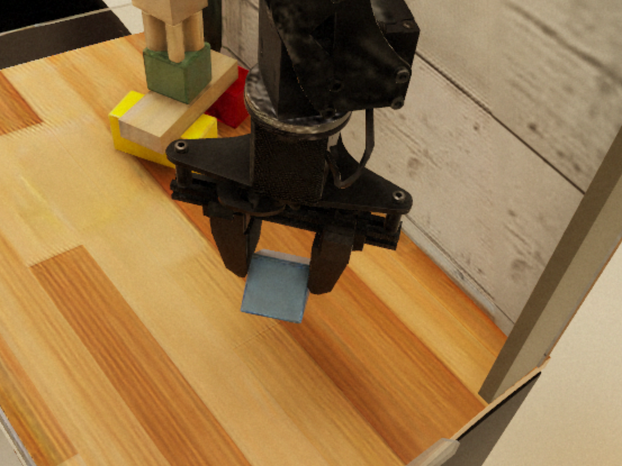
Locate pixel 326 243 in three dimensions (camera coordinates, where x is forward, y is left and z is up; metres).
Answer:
(0.300, -0.007, -0.004)

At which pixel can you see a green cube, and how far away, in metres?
(170, 73), 0.438 metres

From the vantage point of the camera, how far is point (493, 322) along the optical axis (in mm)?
416

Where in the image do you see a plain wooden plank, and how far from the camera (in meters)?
(168,116), 0.444 meters

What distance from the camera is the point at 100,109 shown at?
509mm

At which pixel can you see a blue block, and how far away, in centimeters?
(279, 286), 33.9 centimeters

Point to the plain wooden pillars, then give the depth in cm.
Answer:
(154,27), 42.4 cm

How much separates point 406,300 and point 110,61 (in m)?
0.288

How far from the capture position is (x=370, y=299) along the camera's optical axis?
42.0 cm

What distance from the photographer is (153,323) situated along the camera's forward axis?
1.299 ft

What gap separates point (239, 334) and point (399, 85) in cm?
19.9

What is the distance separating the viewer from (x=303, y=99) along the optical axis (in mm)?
244

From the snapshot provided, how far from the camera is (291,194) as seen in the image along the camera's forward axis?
0.289 m

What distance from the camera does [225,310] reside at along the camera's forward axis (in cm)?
40.6

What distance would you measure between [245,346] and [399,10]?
0.214 metres

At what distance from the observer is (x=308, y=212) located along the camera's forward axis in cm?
30.8

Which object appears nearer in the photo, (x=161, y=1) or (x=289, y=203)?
(x=289, y=203)

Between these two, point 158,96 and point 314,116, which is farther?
point 158,96

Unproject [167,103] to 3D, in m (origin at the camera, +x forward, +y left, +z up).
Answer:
(0.451, 0.086, 0.078)

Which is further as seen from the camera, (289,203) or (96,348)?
(96,348)

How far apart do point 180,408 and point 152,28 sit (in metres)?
0.214
